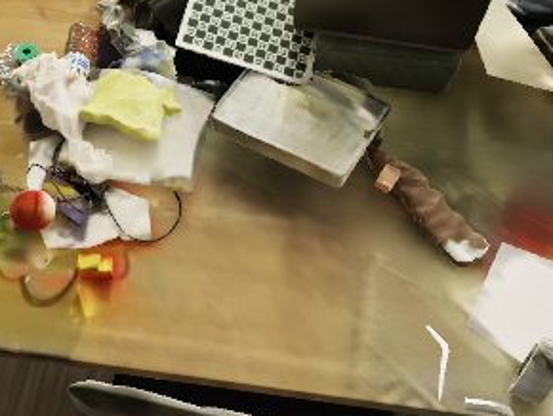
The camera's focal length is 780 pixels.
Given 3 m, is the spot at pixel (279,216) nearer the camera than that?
yes
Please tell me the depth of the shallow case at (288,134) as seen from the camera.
approx. 1.49 m
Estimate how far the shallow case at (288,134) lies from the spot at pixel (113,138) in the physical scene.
approx. 0.35 m
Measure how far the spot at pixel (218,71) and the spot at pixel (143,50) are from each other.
approx. 0.16 m
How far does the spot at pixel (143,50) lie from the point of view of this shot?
approx. 1.60 m
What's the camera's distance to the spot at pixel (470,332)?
approx. 1.38 m
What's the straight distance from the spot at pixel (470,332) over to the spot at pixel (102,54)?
approx. 0.94 m
